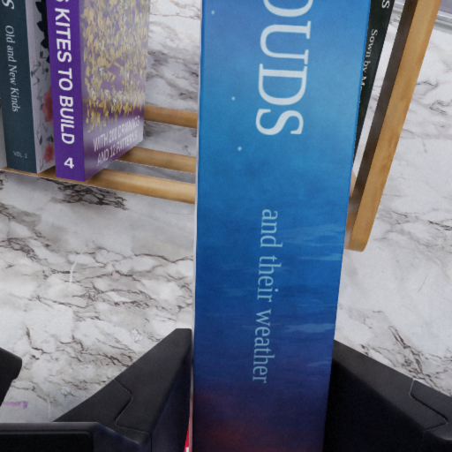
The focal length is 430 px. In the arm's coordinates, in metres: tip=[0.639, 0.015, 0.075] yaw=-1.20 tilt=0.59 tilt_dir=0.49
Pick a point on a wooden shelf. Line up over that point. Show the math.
Wooden shelf: pixel (412, 27)
Going straight down, the gripper lands at: (231, 371)
Offset right in the picture ≈ 0.091 m
Offset up in the picture ≈ 0.162 m
Picture right, in the arm's axes = (cos(yaw), sin(yaw)) = (cos(-1.20), sin(-1.20)) = (0.362, -0.932)
Picture up, in the arm's axes = (-sin(yaw), cos(yaw)) = (0.932, 0.362)
Move = offset right × picture right + offset up × picture up = 0.091 × (0.362, -0.932) + 0.162 × (0.932, 0.362) = (0.184, -0.026) m
New position = tip + move = (0.639, 0.015) + (0.184, -0.026) = (0.823, -0.011) m
Length of the move = √(0.184² + (-0.026)²) = 0.186 m
Lined up before moving (within 0.02 m)? 0.186 ≥ 0.02, so no
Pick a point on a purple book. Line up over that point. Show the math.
Purple book: pixel (83, 66)
Going straight down, the gripper lands at: (231, 371)
Offset right in the picture ≈ -0.088 m
Offset up in the picture ≈ 0.171 m
Picture right, in the arm's axes = (cos(yaw), sin(yaw)) = (cos(-1.20), sin(-1.20)) = (0.362, -0.932)
Picture up, in the arm's axes = (-sin(yaw), cos(yaw)) = (0.932, 0.362)
Move = offset right × picture right + offset up × picture up = -0.088 × (0.362, -0.932) + 0.171 × (0.932, 0.362) = (0.128, 0.144) m
New position = tip + move = (0.639, 0.015) + (0.128, 0.144) = (0.767, 0.159) m
Length of the move = √(0.128² + 0.144²) = 0.193 m
Lined up before moving (within 0.02 m)? 0.193 ≥ 0.02, so no
